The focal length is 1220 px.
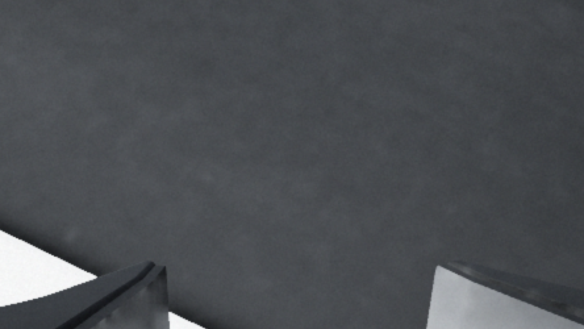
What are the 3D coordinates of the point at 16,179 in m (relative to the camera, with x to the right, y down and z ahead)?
(-0.062, 0.003, 0.271)

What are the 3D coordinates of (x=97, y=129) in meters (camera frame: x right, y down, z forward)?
(-0.045, -0.008, 0.279)

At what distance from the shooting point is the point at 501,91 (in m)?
0.290

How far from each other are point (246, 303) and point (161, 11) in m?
0.082

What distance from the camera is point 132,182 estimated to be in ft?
0.892

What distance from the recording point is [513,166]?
0.916ft

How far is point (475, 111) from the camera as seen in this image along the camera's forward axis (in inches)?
11.30

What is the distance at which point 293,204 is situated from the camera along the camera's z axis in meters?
0.271

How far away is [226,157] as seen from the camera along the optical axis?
0.908 feet

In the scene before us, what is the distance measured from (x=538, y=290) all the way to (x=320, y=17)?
211 mm

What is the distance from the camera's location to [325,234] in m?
0.267

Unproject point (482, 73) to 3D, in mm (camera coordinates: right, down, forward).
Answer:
(45, -22, 293)

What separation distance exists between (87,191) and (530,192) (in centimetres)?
9.9

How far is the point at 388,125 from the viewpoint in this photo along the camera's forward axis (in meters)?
0.284

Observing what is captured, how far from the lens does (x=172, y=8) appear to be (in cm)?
29.9
